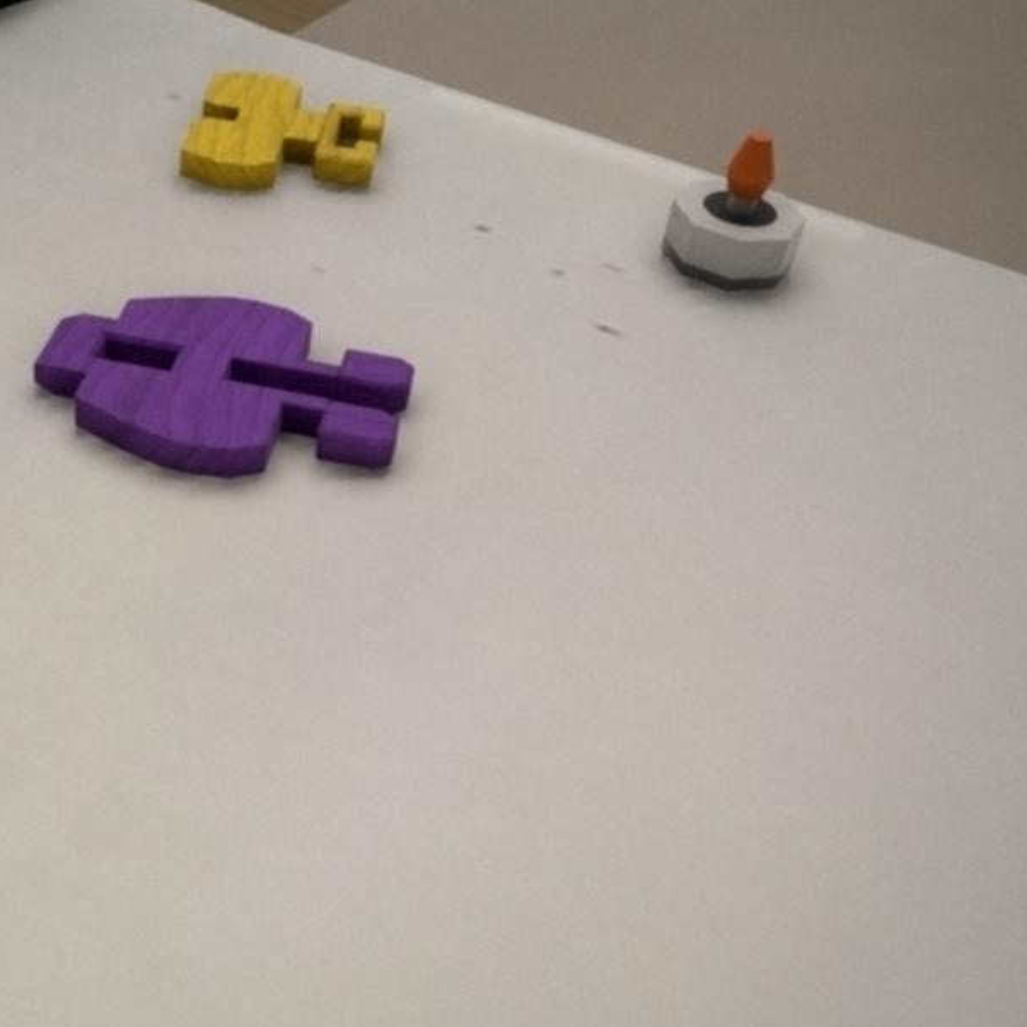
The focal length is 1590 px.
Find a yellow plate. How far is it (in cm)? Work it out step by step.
Position in the image: (248, 103)
Opposite edges: (194, 119), (374, 162)
Apparent size = sqrt((374 - 194)**2 + (162 - 119)**2) = 185 px
Physical size ~ 4.6 cm
Depth = focal length * physical size / apparent size = 1590 * 4.6 / 185 = 39.5 cm
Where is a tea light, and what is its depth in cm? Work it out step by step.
Position in the image: (766, 227)
Opposite edges: (706, 180), (784, 276)
Apparent size = sqrt((784 - 706)**2 + (276 - 180)**2) = 124 px
Physical size ~ 3.0 cm
Depth = focal length * physical size / apparent size = 1590 * 3.0 / 124 = 38.5 cm
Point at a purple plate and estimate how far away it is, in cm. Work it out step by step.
Position in the image: (183, 359)
Opposite edges: (32, 365), (407, 407)
Apparent size = sqrt((407 - 32)**2 + (407 - 365)**2) = 377 px
Physical size ~ 7.2 cm
Depth = focal length * physical size / apparent size = 1590 * 7.2 / 377 = 30.4 cm
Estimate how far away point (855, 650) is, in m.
0.272
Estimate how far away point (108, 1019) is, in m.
0.206
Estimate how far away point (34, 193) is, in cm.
36.4
